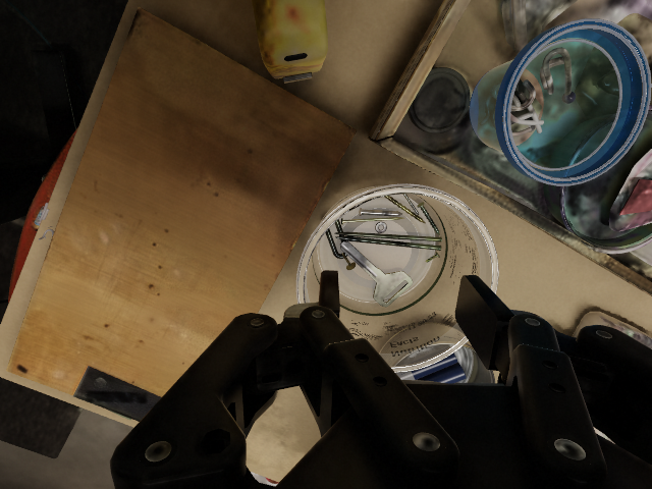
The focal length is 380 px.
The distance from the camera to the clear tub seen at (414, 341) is 10 inches.
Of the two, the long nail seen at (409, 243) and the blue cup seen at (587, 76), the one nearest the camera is the blue cup.
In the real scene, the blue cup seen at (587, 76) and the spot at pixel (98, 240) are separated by 12 inches, point to point.
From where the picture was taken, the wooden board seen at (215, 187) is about 9 inches away.
